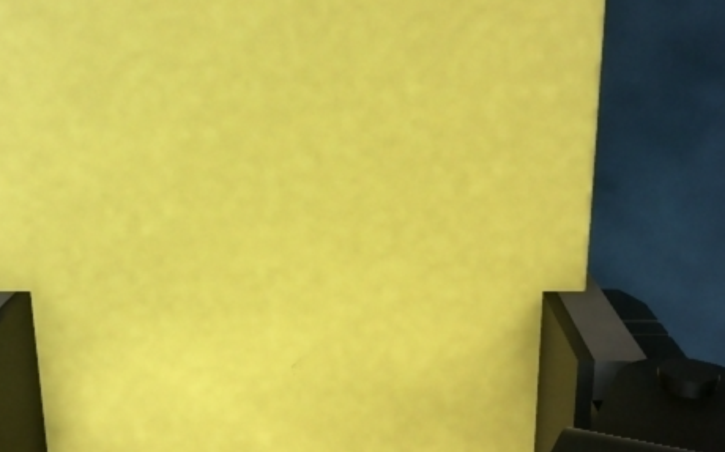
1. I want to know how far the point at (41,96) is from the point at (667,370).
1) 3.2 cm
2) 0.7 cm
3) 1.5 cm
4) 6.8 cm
4)
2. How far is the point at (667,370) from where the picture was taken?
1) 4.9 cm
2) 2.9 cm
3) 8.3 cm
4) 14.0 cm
3)
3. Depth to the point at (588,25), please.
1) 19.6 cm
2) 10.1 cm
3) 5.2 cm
2)
